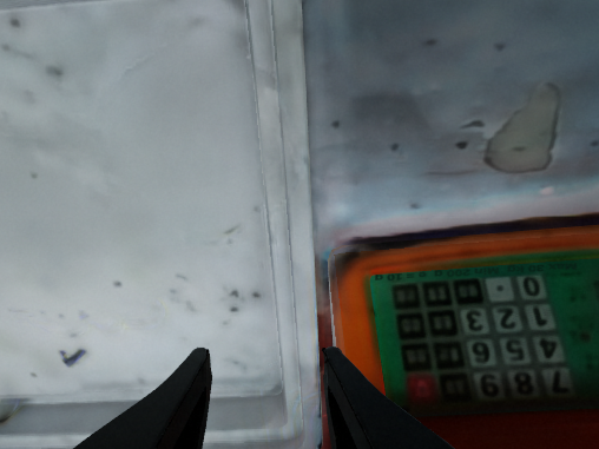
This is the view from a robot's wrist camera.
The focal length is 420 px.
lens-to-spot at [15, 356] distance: 27.6 cm
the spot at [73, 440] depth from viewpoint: 26.9 cm
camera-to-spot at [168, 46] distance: 19.9 cm
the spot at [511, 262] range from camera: 24.0 cm
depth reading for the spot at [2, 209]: 23.1 cm
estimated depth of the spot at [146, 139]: 21.7 cm
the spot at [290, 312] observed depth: 23.0 cm
